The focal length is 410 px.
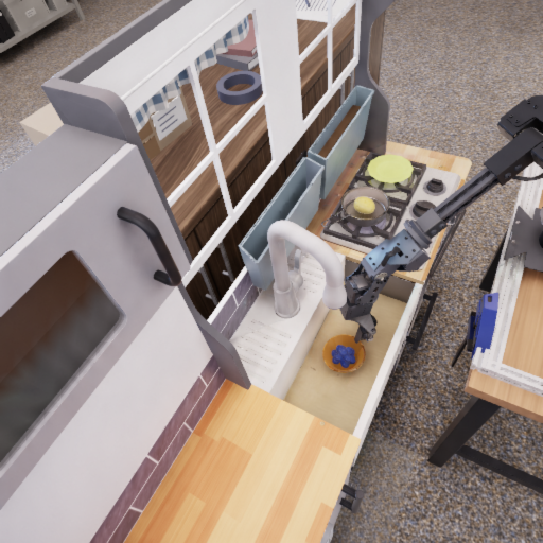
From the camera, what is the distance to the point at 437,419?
113.2cm

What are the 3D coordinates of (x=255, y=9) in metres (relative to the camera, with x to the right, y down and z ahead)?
(-0.020, -0.317, 0.497)

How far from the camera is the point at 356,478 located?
1.07 meters

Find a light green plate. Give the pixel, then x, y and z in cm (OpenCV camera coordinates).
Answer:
[398, 164], at (28.7, -24.1, 93.0)

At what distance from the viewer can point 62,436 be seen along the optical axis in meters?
0.40

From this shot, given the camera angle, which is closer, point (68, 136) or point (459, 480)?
point (68, 136)

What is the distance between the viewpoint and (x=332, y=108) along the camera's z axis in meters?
1.21

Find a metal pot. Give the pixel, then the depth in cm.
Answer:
(372, 219), 81.0 cm

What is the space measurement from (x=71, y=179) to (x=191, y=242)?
0.51 meters

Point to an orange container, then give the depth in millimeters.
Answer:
[328,361], 792 millimeters

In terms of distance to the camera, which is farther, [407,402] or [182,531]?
[407,402]

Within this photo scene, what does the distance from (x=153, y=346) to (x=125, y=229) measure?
0.669 ft

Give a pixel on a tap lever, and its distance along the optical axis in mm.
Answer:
(296, 275), 751 mm

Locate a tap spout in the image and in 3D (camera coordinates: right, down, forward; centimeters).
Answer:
(281, 232), at (1.4, -5.4, 57.8)

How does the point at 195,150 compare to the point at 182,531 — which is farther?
the point at 195,150

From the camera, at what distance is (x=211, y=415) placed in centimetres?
67.4

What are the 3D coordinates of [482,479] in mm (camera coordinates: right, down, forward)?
(530, 525, 1034)

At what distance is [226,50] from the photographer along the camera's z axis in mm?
488

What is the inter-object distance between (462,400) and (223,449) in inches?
31.70

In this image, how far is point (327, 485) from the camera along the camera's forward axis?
0.59 meters

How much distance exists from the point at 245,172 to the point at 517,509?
102.5 centimetres

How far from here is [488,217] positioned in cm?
153.7

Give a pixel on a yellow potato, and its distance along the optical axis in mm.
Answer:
(362, 205), 832 mm
